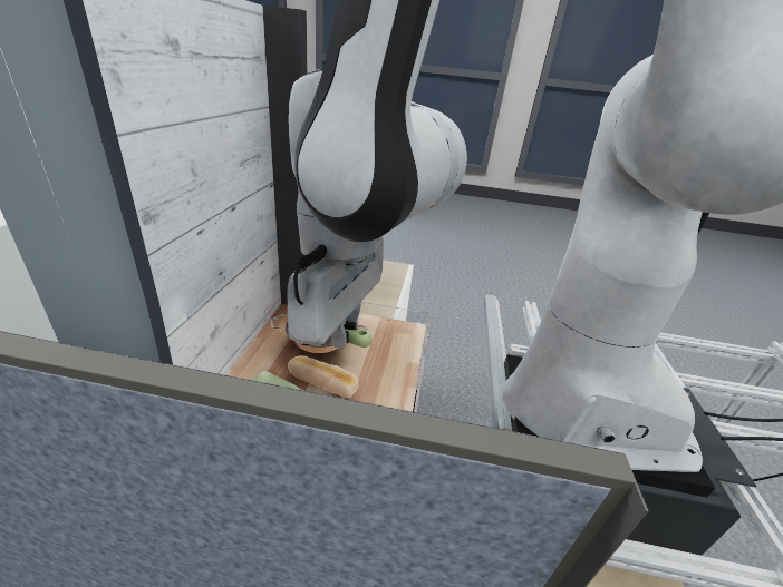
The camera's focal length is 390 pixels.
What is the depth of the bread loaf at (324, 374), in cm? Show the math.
Real size ≈ 9.8 cm
Endpoints: (290, 360), (356, 388)
Apparent size = √((356 − 290)² + (388 − 360)²) = 72 px
Distance from the camera = focal length × real size / apparent size = 390 × 9.8 / 72 = 53.1 cm
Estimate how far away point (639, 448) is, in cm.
43.8
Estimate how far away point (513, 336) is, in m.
1.72
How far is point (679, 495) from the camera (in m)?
0.71
